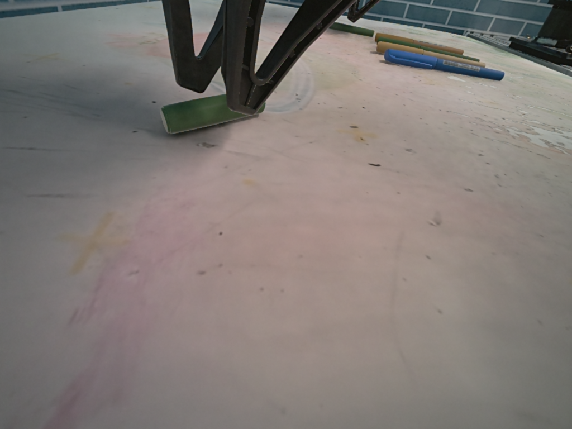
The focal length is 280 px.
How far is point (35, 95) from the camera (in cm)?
14.8
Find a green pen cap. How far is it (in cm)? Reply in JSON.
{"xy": [192, 117], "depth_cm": 13.0}
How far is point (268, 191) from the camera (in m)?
0.109
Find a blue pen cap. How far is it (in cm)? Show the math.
Pixel: (428, 62)
Endpoints: (384, 54), (436, 64)
Size in pixels = sqrt((436 - 384)**2 + (64 - 54)**2) = 53 px
Actual size ~ 5.9 cm
Distance from the camera = focal length * actual size / size in pixels = 280 * 5.9 / 53 = 31.2 cm
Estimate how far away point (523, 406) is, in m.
0.061
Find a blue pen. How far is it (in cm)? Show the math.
Pixel: (464, 71)
Endpoints: (436, 64), (503, 77)
Size in pixels = sqrt((503 - 436)**2 + (77 - 64)**2) = 68 px
Actual size ~ 7.8 cm
Distance from the camera = focal length * actual size / size in pixels = 280 * 7.8 / 68 = 32.1 cm
